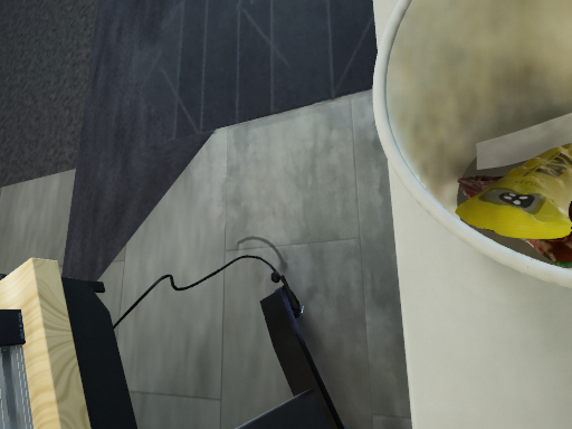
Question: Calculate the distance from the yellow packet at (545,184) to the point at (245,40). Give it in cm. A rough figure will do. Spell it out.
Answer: One hundred fifty-one centimetres.

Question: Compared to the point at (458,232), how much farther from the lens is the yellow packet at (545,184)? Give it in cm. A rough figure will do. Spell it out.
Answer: Three centimetres.

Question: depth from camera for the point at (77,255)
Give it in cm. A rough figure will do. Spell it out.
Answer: One hundred fifty-seven centimetres.

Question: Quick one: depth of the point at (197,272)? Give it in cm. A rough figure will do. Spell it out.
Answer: One hundred twenty-nine centimetres.

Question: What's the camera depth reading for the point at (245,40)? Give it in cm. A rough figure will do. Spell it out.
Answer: One hundred forty-four centimetres.

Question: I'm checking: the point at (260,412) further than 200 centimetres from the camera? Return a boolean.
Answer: False

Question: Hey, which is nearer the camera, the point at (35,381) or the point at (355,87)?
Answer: The point at (35,381).

